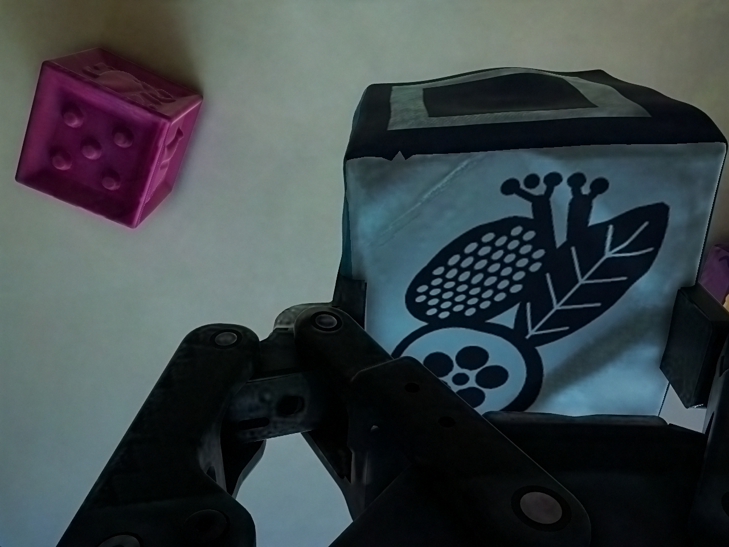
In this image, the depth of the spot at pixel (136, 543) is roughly 7.4 cm.
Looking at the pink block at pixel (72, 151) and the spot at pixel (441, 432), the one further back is the pink block at pixel (72, 151).
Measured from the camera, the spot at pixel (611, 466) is 9.1 cm away.
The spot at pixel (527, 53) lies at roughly 28.9 cm from the camera.
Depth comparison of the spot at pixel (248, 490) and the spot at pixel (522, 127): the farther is the spot at pixel (248, 490).
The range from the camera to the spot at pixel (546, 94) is 16.4 cm.
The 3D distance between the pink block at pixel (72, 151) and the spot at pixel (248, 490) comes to 25.7 cm.
